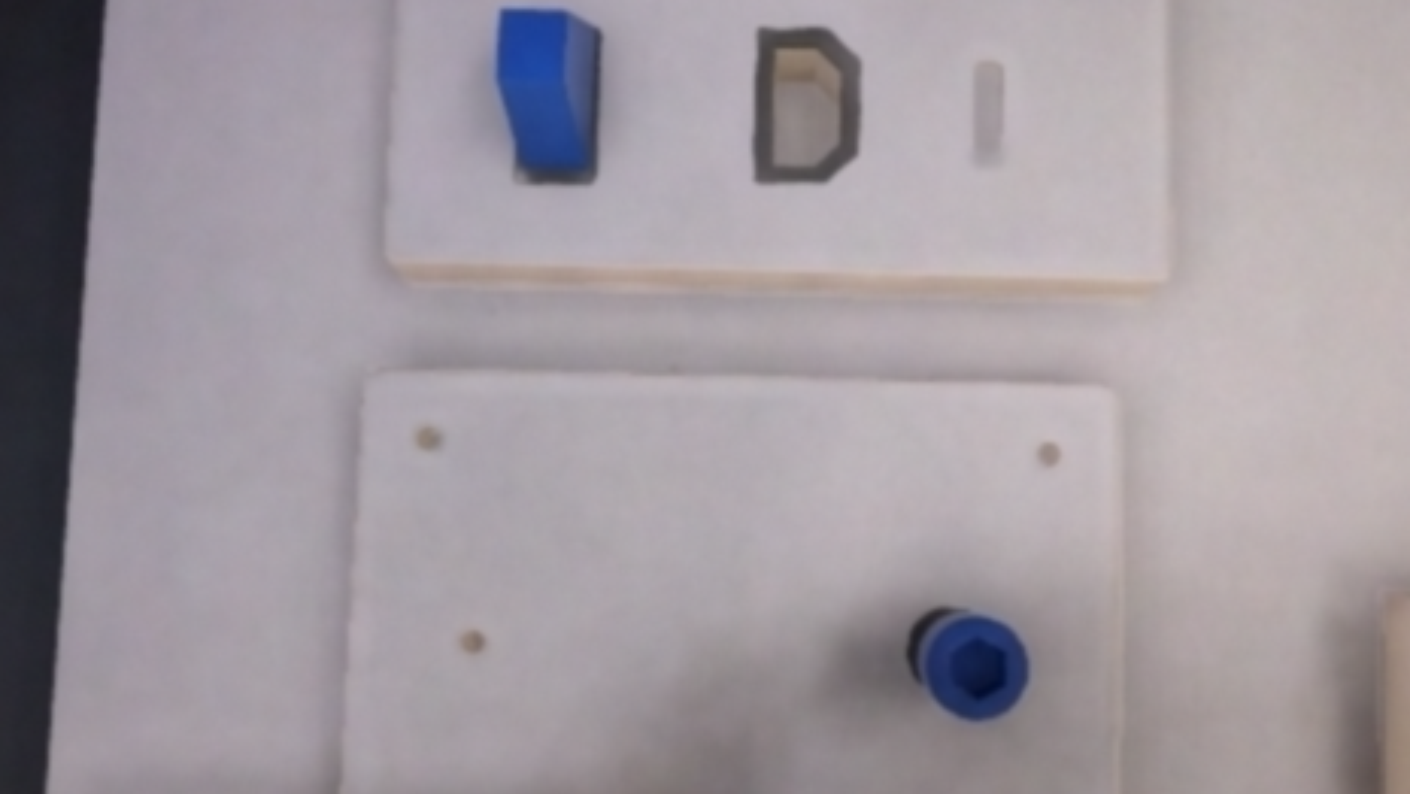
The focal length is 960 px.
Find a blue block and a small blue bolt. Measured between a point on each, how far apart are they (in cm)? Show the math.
Blue block: pixel (547, 62), depth ≈ 12.7 cm
Small blue bolt: pixel (971, 656), depth ≈ 12.4 cm
Difference in the image plane ≈ 9.6 cm
Depth difference = 12.7 - 12.4 = 0.3 cm
Distance = √(difference in the image plane² + depth difference²) = √(9.6² + 0.3²) = 9.6 cm
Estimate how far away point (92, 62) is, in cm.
16.0
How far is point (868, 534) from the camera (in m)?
0.139
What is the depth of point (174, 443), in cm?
14.9
